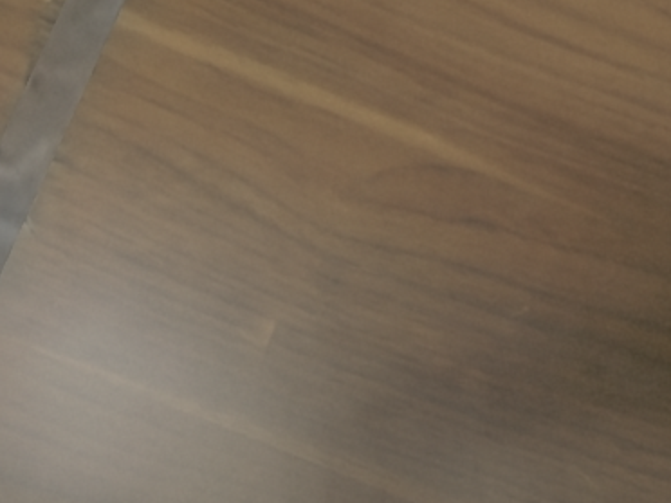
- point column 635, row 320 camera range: 0.329 m
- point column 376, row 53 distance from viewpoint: 0.340 m
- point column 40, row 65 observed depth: 0.342 m
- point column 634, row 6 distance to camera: 0.340 m
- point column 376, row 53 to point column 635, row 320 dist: 0.121 m
